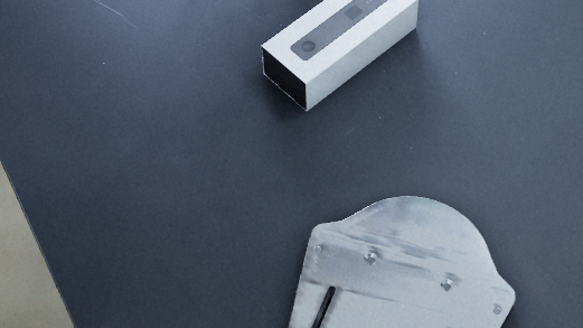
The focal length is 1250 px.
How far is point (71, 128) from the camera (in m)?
1.200
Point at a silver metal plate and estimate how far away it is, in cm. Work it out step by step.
Pixel: (432, 263)
Edges: (295, 296), (515, 296)
Span in pixels = 515 - 295 = 220 px
Physical span ≈ 18.9 cm
Depth = focal length · physical span / span in pixels = 1250 · 18.9 / 220 = 107.4 cm
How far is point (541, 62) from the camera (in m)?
1.258
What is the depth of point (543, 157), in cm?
118.7
